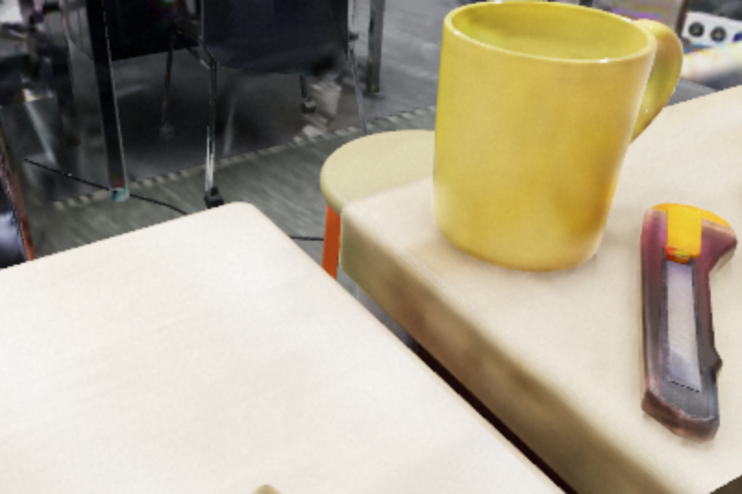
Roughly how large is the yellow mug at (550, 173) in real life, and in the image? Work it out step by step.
True size ~ 12.7 cm
Edge pixels: (542, 271), (566, 3)
Size in the image = sqrt((566 - 542)**2 + (271 - 3)**2) = 269 px
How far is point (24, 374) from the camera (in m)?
0.262
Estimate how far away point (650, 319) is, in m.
0.271
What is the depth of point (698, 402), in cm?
23.5
